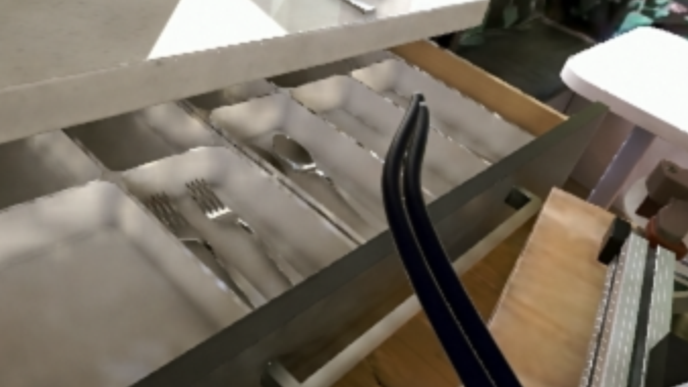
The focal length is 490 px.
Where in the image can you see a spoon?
(288,145)

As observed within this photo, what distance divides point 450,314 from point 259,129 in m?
0.58

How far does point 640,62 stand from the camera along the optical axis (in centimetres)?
125.5

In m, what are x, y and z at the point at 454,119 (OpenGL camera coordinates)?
(0.171, 0.109, -0.755)

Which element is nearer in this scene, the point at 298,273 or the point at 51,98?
the point at 51,98

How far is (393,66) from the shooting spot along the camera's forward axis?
0.80 m

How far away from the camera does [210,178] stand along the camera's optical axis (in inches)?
21.77

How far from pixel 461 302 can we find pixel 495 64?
1.68 metres

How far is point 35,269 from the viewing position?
0.43 m

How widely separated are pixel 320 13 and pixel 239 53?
136 millimetres

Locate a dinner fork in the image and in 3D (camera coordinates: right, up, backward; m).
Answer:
(290,273), at (-0.049, -0.078, -0.461)

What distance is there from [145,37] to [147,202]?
0.15 m

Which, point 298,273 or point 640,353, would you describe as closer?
point 640,353

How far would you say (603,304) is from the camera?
349 mm

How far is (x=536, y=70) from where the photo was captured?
1.68 metres

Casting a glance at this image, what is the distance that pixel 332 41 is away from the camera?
1.807ft

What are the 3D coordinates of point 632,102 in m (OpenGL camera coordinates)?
(0.609, 0.186, -1.025)

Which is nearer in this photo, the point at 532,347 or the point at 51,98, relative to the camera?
the point at 532,347

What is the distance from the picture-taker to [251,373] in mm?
292
